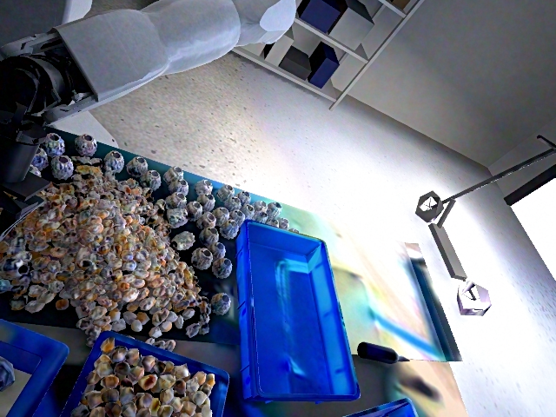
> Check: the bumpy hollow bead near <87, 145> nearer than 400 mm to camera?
No.
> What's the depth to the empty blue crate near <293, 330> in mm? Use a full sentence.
The distance between the camera and the empty blue crate near <293, 330> comes out to 813 mm.
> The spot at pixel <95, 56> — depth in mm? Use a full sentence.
In camera coordinates, the spot at pixel <95, 56> has a depth of 463 mm.
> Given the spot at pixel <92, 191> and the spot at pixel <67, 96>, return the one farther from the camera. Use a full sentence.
Checking the spot at pixel <92, 191> against the spot at pixel <67, 96>, the farther from the camera turns out to be the spot at pixel <92, 191>.
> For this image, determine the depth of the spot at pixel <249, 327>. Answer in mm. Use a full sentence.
The z-distance from the camera to the spot at pixel <249, 327> is 694 mm.
